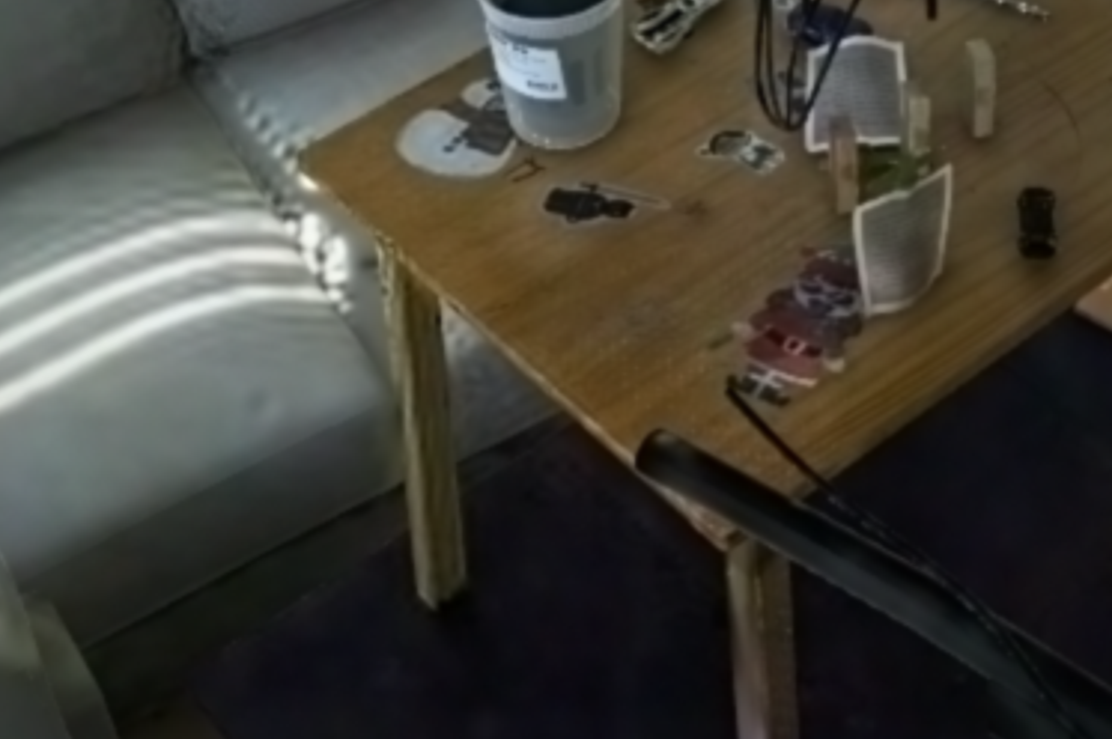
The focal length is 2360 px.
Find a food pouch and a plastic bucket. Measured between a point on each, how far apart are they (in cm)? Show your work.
Food pouch: at (895, 242), depth ≈ 161.8 cm
Plastic bucket: at (570, 52), depth ≈ 172.4 cm
Gap in the image plane ≈ 26.6 cm
Depth gap = 172.4 - 161.8 = 10.6 cm
Total distance = √(gap in the image plane² + depth gap²) = √(26.6² + 10.6²) = 28.6 cm
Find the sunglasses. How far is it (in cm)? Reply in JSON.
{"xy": [663, 28], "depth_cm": 187.9}
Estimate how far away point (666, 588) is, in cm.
214.8
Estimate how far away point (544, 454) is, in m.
2.27
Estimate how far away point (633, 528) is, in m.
2.20
